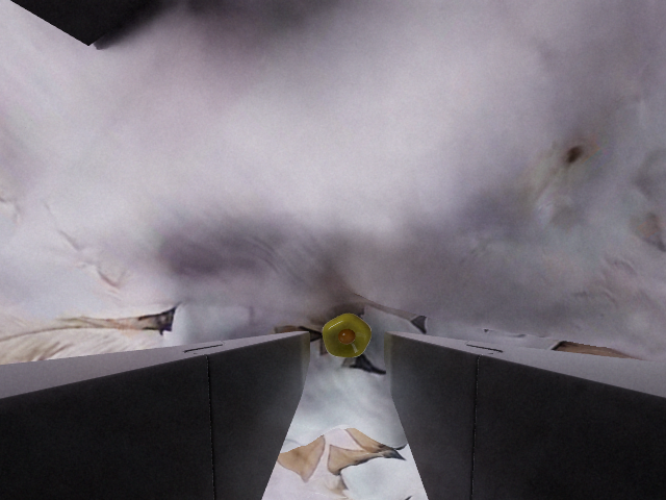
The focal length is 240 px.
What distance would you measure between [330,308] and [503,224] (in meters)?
0.069

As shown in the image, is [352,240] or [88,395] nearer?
[88,395]

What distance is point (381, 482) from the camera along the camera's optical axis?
0.120m

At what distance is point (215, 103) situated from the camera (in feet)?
0.244

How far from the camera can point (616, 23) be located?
6.4cm

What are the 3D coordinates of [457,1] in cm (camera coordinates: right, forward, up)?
(3.6, 6.4, 7.0)

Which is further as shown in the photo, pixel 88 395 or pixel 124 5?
pixel 124 5

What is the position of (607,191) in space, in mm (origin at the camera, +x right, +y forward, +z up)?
(98, 76, 21)

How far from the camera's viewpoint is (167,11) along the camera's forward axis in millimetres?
68

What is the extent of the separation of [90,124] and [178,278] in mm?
53

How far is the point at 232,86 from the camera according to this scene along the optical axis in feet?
0.239

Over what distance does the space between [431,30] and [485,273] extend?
75mm

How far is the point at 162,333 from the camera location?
98mm

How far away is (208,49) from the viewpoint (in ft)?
0.231

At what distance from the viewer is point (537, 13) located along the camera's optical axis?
0.063 meters

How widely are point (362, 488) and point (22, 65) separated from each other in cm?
20.3
